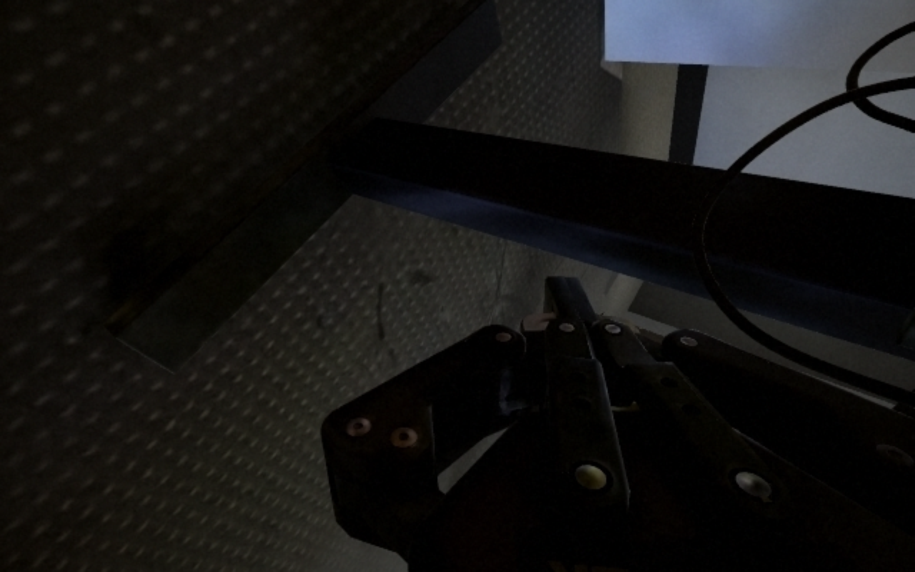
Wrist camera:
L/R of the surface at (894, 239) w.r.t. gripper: right
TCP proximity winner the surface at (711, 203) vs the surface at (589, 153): the surface at (711, 203)
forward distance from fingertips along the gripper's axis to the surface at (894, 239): 9cm
